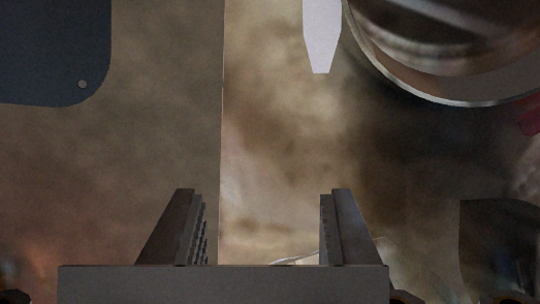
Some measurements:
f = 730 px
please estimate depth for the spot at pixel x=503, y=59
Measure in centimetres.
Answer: 36.5 centimetres.
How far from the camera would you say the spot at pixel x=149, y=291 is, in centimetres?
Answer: 5.9 centimetres.
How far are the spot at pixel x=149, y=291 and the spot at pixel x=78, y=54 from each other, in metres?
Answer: 0.911 metres.
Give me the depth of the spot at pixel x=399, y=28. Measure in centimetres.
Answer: 35.7 centimetres.
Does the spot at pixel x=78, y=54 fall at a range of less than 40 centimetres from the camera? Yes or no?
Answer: No.
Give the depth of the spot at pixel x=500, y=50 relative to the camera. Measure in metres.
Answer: 0.363 metres.
